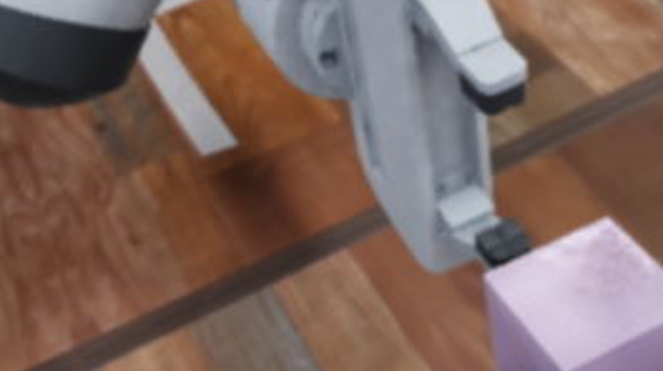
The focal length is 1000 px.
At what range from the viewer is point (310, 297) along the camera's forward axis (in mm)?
581

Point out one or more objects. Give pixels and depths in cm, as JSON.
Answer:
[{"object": "purple block", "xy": [563, 337], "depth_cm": 29.6}]

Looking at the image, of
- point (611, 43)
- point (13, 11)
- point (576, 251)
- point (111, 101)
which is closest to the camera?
point (576, 251)

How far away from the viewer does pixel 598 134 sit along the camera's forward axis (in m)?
0.631

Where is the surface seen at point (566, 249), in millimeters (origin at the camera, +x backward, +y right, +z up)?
(-324, 78, -21)

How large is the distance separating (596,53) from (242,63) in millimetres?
254

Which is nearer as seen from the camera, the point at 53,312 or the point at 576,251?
the point at 576,251

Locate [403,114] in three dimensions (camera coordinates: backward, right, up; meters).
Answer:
(-0.385, 0.028, 0.028)

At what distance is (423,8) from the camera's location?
1.104 feet

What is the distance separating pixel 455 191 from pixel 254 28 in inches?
4.50

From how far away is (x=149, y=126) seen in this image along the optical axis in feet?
2.322

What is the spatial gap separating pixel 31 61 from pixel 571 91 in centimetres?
36.3

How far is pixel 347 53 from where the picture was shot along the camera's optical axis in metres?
0.423

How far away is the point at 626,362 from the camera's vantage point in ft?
0.972

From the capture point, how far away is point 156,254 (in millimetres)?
625

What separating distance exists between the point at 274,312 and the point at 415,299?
0.267ft

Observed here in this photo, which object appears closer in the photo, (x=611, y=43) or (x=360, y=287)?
(x=360, y=287)

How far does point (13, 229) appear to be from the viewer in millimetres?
660
